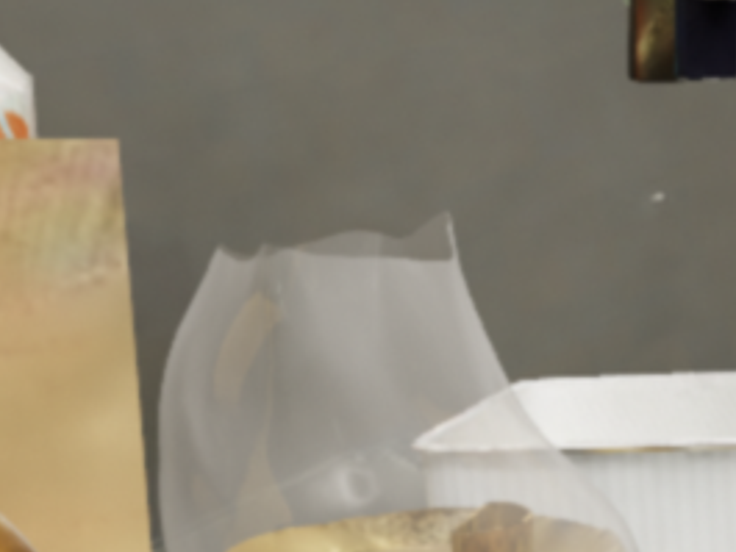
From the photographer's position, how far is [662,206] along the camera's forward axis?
90.3cm

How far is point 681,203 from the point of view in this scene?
0.91 metres

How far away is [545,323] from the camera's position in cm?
88.2

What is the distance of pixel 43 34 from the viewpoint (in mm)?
802

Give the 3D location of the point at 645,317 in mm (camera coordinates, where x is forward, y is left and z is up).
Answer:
(900, -175, -26)

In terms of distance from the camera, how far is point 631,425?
77.4cm

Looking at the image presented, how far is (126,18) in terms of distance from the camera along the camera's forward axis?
2.672 ft

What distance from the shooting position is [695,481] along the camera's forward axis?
49.5cm

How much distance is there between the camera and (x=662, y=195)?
2.963 ft

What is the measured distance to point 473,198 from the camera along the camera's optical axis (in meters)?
0.87

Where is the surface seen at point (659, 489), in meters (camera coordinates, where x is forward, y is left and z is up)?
(0.499, -0.103, -0.075)
